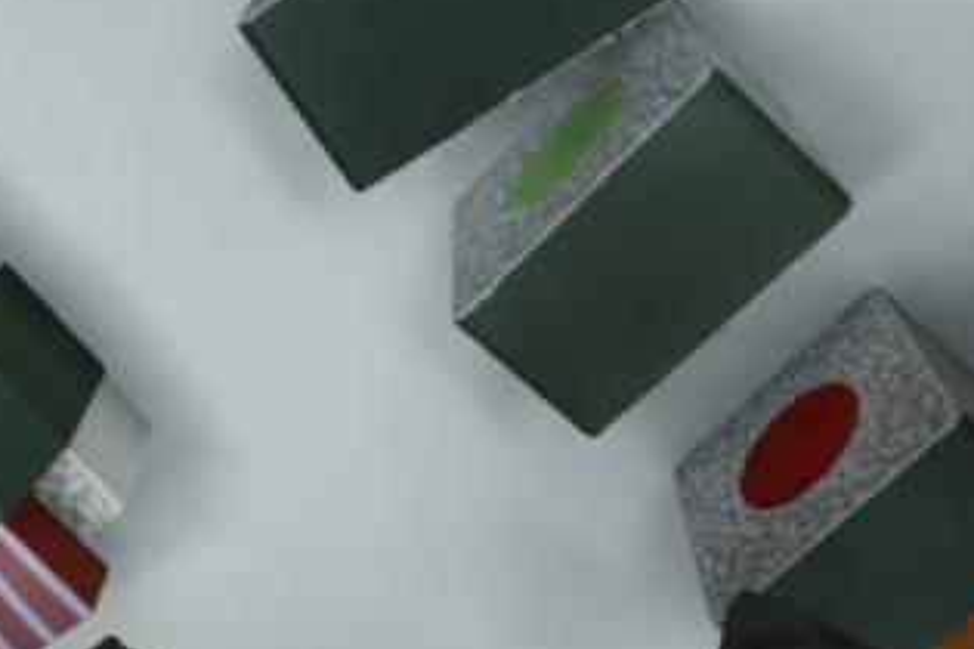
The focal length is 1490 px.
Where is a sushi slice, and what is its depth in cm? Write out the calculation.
Location: (536, 245)
Endpoints: (498, 359), (768, 89)
Size in pixels = √((768 - 498)² + (359 - 89)²) = 382 px
Physical size ≈ 4.0 cm
Depth = focal length × physical size / size in pixels = 1490 × 4.0 / 382 = 15.6 cm
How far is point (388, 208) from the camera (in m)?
0.19
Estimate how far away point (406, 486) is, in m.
0.20
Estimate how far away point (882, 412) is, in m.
0.17
